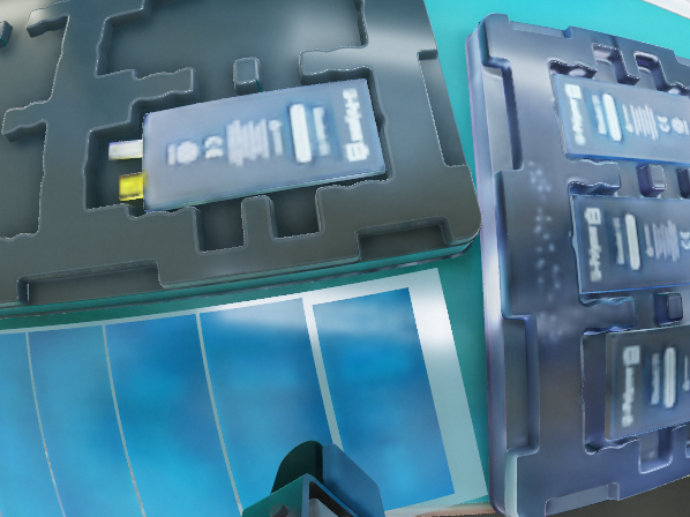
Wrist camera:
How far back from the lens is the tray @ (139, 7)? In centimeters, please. 18
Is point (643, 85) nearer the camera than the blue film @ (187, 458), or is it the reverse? blue film @ (187, 458)
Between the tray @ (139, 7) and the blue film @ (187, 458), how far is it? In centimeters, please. 20
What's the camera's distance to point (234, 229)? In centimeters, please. 17
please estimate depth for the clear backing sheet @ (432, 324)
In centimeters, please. 18
